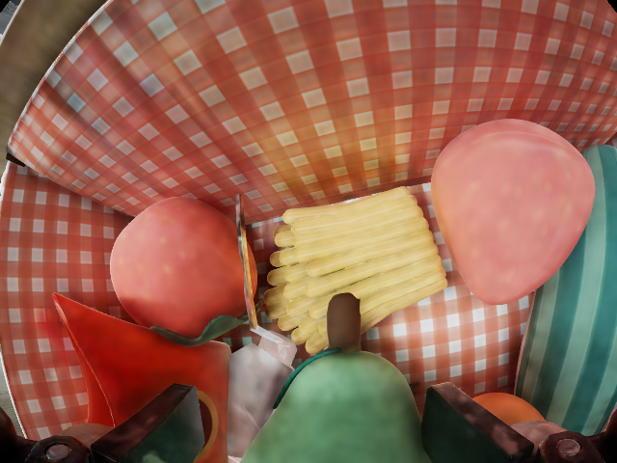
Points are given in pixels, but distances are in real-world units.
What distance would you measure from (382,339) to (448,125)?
0.253 ft

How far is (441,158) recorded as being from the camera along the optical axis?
62 mm

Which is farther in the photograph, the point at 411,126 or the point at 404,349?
the point at 404,349

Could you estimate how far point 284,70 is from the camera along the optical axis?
4.8 centimetres

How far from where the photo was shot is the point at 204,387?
77 millimetres

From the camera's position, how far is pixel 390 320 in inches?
3.56

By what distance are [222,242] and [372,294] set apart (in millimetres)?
50

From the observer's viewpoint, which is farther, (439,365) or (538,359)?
(439,365)

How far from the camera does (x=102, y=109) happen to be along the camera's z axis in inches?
1.82

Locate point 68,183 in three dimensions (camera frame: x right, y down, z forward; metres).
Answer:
(-0.089, -0.018, 0.067)

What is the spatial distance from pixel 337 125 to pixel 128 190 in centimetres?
7.5

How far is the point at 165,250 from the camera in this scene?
0.217 feet

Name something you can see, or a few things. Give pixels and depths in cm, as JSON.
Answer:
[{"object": "red plush fruit", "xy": [180, 254], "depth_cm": 6.8}, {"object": "yellow toy fries", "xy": [374, 265], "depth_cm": 7.9}]

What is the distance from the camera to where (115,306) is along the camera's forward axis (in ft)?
0.258

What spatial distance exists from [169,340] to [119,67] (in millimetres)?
78

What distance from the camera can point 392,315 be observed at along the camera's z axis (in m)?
0.090

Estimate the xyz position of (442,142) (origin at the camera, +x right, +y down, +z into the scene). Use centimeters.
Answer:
(4.2, -2.8, 7.1)

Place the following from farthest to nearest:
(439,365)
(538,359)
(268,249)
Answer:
1. (268,249)
2. (439,365)
3. (538,359)
